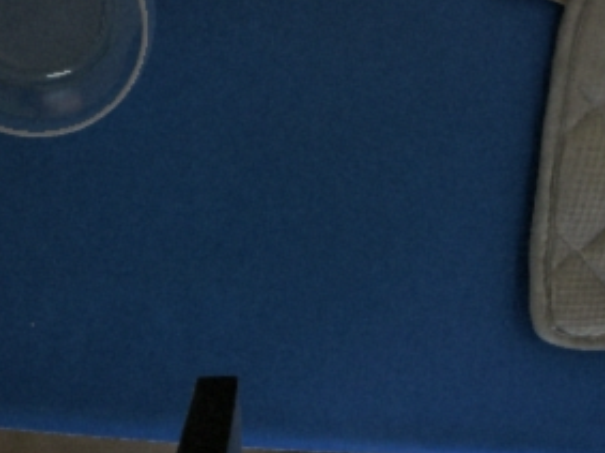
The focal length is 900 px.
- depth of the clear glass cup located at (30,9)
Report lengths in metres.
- 0.368 meters
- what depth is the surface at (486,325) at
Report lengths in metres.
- 0.480 meters
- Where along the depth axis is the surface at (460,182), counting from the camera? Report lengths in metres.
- 0.449 meters
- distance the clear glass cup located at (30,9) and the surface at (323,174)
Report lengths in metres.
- 0.151 meters
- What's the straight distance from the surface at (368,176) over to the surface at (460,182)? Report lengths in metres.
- 0.049 meters
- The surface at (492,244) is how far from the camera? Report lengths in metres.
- 0.465 meters
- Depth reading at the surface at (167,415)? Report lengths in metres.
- 0.455 meters
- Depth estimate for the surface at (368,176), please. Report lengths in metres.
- 0.436 meters
